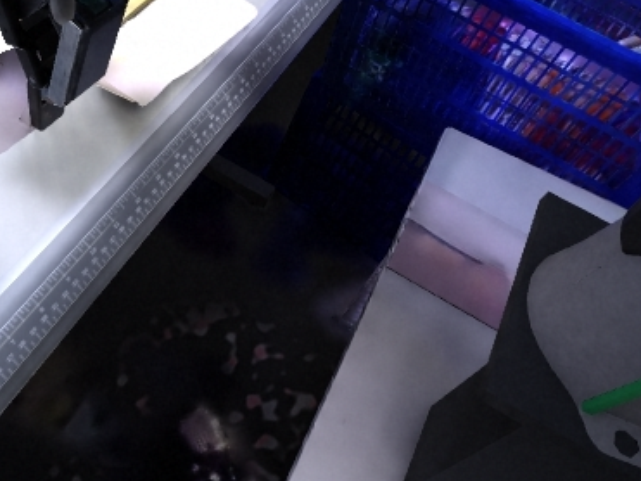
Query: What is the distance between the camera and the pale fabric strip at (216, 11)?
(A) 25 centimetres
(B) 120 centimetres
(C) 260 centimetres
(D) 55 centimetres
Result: D
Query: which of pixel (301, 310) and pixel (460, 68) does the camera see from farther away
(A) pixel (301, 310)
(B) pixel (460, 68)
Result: A
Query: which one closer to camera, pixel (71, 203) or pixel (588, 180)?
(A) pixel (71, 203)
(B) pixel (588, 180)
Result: A
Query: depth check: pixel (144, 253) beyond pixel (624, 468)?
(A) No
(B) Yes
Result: B
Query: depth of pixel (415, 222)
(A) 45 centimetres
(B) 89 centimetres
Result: B
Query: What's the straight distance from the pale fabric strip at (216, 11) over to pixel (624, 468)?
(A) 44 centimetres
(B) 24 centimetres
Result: A
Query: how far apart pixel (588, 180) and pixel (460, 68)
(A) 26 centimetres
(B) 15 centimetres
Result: A
